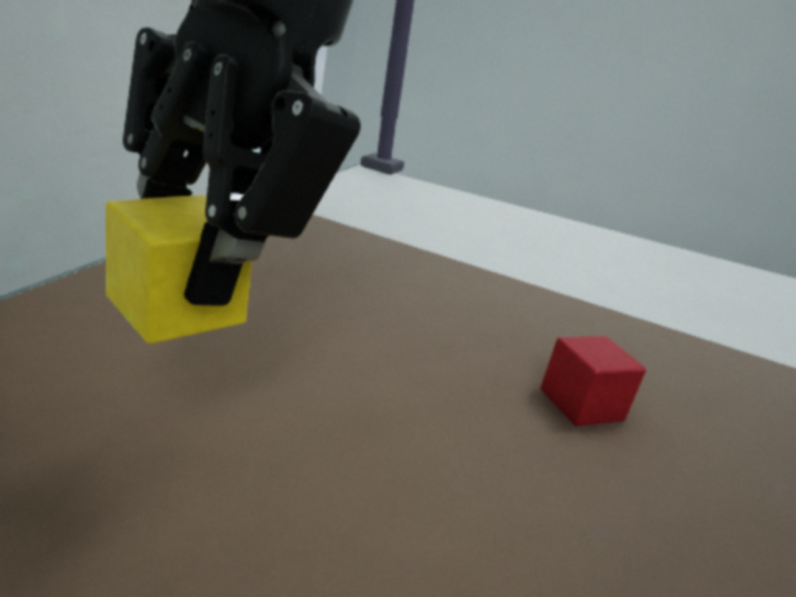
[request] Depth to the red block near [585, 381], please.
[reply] 0.458 metres
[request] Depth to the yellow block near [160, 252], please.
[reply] 0.260 metres
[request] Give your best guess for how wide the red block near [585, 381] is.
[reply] 0.068 metres
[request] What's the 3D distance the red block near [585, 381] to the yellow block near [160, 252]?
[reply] 0.317 metres
